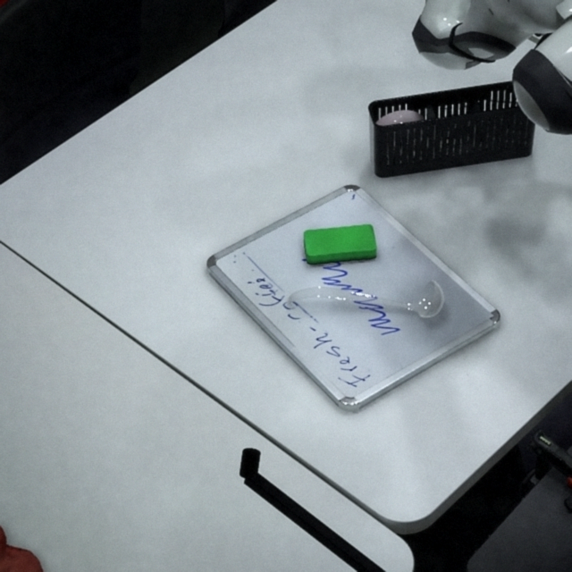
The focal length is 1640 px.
[INFO] length (the green eraser) (m): 0.10
